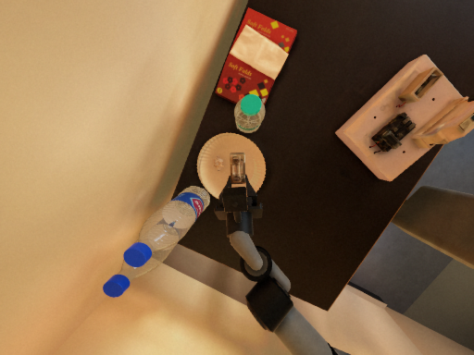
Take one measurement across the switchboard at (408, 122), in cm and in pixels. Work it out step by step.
True span ≈ 18.4 cm
Endpoints: (378, 90), (432, 146)
Span in the image = √((432 − 378)² + (146 − 90)²) = 78 px
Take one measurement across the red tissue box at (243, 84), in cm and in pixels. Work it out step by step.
True span ≈ 13.7 cm
Endpoints: (221, 73), (268, 96)
Span in the image = √((268 − 221)² + (96 − 73)²) = 52 px
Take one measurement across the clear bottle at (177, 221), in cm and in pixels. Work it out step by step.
True span ≈ 7.1 cm
Endpoints: (163, 207), (187, 232)
Span in the image = √((187 − 163)² + (232 − 207)²) = 35 px
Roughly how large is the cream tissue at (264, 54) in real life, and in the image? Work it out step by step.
True span ≈ 13.0 cm
Endpoints: (237, 38), (282, 65)
Span in the image = √((282 − 237)² + (65 − 38)²) = 52 px
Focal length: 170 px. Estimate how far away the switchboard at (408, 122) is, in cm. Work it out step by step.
Distance from the camera = focal length × true span / span in the image = 170 × 18.4 / 78 = 40.1 cm
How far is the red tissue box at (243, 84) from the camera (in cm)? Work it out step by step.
Distance from the camera = focal length × true span / span in the image = 170 × 13.7 / 52 = 44.8 cm
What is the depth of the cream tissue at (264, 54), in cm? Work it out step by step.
Distance from the camera = focal length × true span / span in the image = 170 × 13.0 / 52 = 42.5 cm
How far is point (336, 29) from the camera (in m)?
0.42
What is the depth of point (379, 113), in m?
0.41
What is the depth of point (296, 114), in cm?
46.4
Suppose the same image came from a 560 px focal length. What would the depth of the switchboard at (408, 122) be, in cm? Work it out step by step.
Distance from the camera = focal length × true span / span in the image = 560 × 18.4 / 78 = 132.1 cm
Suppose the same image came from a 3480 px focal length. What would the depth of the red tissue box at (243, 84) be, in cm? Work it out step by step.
Distance from the camera = focal length × true span / span in the image = 3480 × 13.7 / 52 = 916.8 cm
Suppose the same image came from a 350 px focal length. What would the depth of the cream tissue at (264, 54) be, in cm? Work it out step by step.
Distance from the camera = focal length × true span / span in the image = 350 × 13.0 / 52 = 87.5 cm
